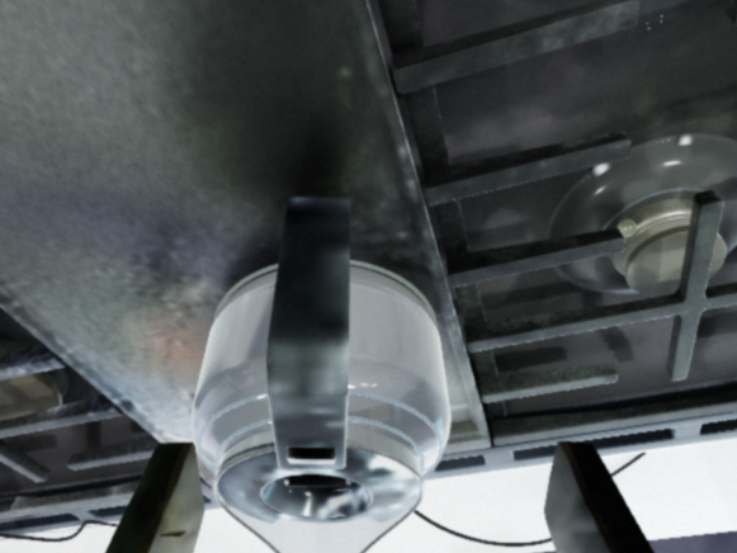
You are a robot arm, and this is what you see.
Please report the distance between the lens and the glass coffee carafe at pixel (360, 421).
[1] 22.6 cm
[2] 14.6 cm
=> 1
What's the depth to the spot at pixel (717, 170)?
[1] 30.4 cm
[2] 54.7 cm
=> 1
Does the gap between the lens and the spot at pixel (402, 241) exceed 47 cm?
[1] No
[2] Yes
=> 1
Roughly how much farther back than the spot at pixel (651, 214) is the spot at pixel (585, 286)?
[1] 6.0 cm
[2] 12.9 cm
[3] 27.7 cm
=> 1
